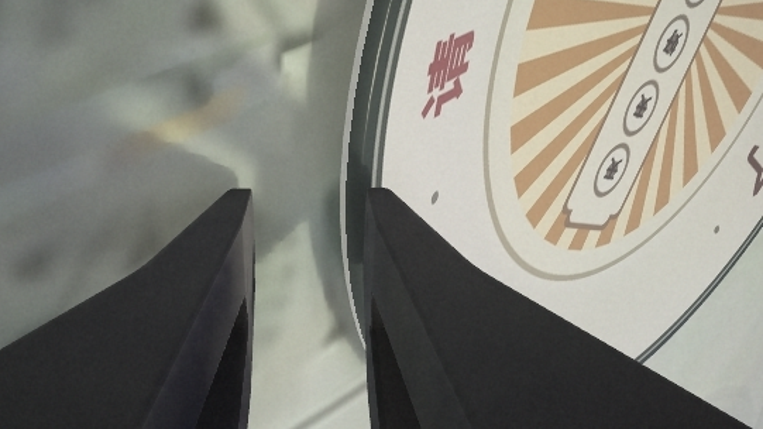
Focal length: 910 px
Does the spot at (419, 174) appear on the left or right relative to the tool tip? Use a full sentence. To center on the spot at (419, 174), the arm must translate right.
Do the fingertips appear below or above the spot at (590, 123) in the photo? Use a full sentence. In the photo, the fingertips are below the spot at (590, 123).
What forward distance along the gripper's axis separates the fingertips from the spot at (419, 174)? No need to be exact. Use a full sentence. The axial distance from the jaws to the spot at (419, 174) is 0.01 metres.
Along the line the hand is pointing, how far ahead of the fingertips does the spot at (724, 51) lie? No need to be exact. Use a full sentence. Moving straight along its axis, the tool tip reaches the level of the spot at (724, 51) after 0.08 metres.
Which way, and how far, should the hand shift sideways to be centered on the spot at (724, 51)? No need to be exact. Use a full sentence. To line the gripper up with the spot at (724, 51), it needs to move 0.09 metres right.
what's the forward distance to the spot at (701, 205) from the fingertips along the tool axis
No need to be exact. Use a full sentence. The forward offset of the spot at (701, 205) from the gripper's fingertips along the tool axis is 0.08 metres.
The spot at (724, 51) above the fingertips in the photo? Yes.
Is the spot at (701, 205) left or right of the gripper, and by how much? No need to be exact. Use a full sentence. The horizontal offset in the image from the tool tip to the spot at (701, 205) is 0.09 metres right.
